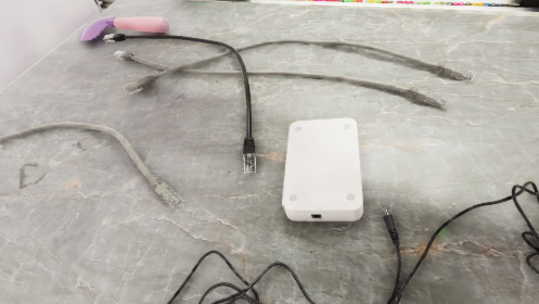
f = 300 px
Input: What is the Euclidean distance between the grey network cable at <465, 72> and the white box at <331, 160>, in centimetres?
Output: 19.2 cm
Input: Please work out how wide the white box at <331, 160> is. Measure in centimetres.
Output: 6.8 cm
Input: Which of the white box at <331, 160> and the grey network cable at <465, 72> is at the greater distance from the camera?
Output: the grey network cable
